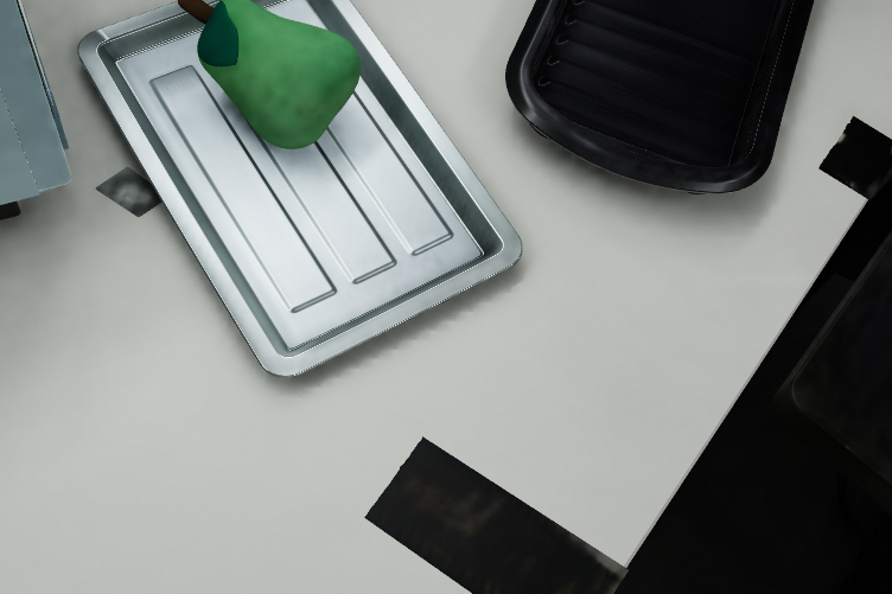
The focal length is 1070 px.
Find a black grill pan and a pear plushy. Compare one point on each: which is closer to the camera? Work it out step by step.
Black grill pan: pixel (705, 84), depth ≈ 63.9 cm
Pear plushy: pixel (276, 78), depth ≈ 52.9 cm
Compare the depths: 52.9 < 63.9
Answer: pear plushy
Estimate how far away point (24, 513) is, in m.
0.47
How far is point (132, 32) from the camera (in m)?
0.58
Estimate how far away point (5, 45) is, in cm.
41.9
